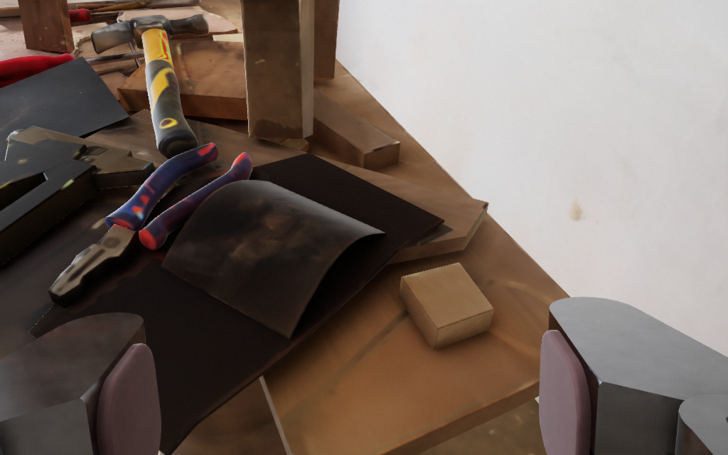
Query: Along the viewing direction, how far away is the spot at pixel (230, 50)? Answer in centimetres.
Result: The spot at pixel (230, 50) sits about 62.9 cm away.
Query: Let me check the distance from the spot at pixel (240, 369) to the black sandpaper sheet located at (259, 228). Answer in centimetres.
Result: roughly 9.1 cm
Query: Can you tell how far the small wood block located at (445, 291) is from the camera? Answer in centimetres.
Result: I'd say 36.1 cm.
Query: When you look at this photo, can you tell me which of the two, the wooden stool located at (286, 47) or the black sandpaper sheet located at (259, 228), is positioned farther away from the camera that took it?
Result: My answer is the wooden stool.
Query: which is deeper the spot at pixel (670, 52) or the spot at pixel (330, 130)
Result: The spot at pixel (670, 52) is deeper.
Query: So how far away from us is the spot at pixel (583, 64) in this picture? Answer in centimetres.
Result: I'd say 100.7 cm.
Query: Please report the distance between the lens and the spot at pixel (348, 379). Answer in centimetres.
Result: Somewhere near 33.0 cm.
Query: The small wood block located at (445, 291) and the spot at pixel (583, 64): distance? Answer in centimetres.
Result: The distance is about 80.6 cm.
